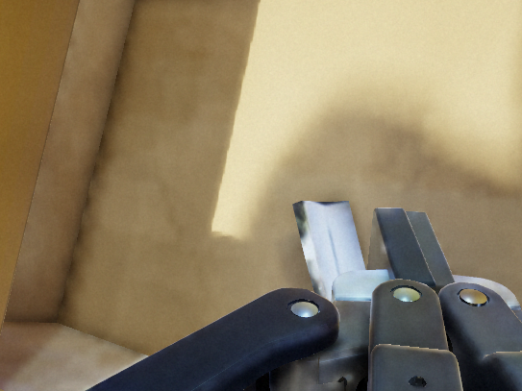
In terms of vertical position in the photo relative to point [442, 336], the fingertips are further up.
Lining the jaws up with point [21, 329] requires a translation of 19.4 cm to the left and 17.9 cm down.
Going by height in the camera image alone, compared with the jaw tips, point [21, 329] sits lower.
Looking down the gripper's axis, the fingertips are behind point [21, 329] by 24.3 cm.
